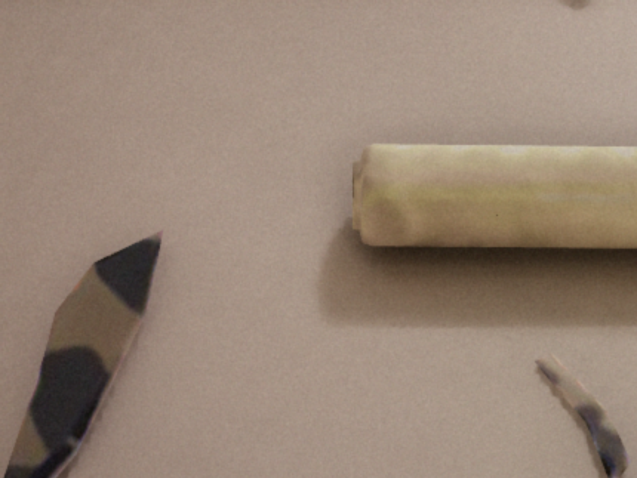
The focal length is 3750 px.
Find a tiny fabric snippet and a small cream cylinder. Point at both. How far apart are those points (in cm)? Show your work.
Tiny fabric snippet: pixel (565, 379), depth ≈ 58.6 cm
Small cream cylinder: pixel (497, 212), depth ≈ 59.2 cm
Offset across the image ≈ 2.8 cm
Depth offset = 59.2 − 58.6 = 0.6 cm
Straight-line distance = √(offset across the image² + depth offset²) = √(2.8² + 0.6²) = 2.9 cm
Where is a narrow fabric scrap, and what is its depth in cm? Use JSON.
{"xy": [71, 349], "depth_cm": 58.4}
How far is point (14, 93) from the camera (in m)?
0.619
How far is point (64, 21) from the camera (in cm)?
62.9
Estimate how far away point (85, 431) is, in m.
0.575
